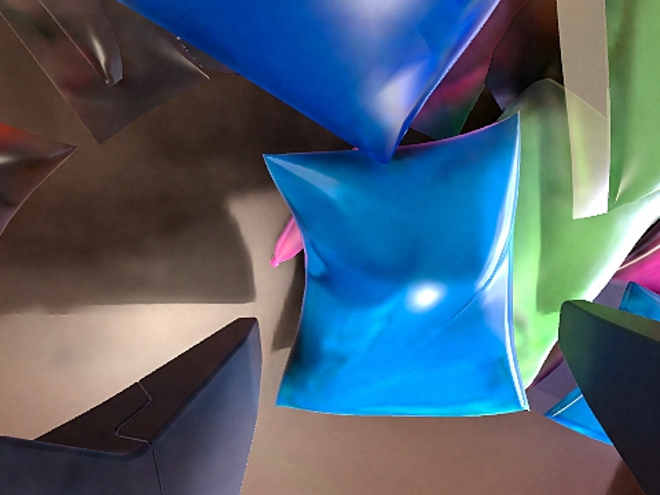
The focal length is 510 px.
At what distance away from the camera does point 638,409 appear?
0.08 meters

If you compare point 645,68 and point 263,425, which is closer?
point 645,68

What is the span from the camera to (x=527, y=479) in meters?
0.16

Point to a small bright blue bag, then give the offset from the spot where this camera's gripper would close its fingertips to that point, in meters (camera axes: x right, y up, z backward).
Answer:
[448, 275], offset (0.005, 0.013, 0.015)

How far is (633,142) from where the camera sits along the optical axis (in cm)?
9.8

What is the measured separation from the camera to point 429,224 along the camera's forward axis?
3.64 inches

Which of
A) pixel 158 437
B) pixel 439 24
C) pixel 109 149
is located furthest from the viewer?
pixel 109 149

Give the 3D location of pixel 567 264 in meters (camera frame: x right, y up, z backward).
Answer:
(0.051, -0.004, -0.111)

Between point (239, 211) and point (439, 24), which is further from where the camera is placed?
point (239, 211)

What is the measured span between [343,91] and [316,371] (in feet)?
0.18

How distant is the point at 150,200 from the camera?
10.8cm

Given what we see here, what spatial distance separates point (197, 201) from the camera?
11.1cm

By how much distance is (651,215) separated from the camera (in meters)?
0.11

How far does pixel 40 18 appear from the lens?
0.277 feet

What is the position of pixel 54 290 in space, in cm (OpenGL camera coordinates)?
(-5.9, -0.9, -10.9)

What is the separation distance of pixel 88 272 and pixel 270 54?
6.2cm

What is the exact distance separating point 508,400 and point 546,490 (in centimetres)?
7.6
